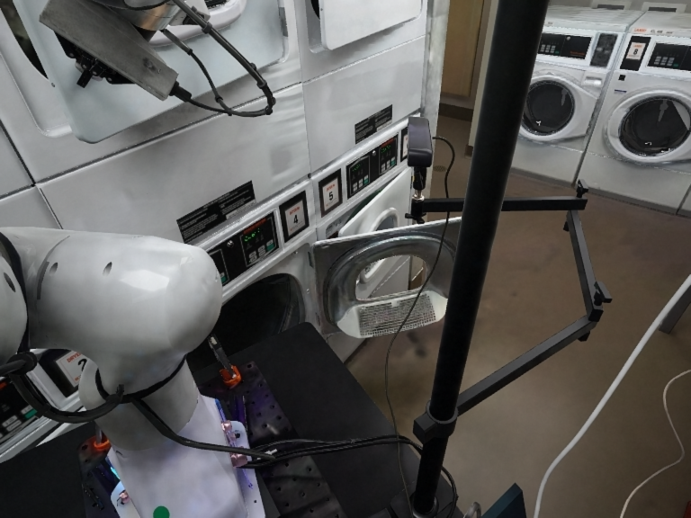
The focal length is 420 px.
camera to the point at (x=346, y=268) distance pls 1.49 m.
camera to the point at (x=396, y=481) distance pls 0.62 m.
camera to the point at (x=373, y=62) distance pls 1.35 m.
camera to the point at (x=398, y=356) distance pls 2.12 m.
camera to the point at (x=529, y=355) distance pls 0.52 m.
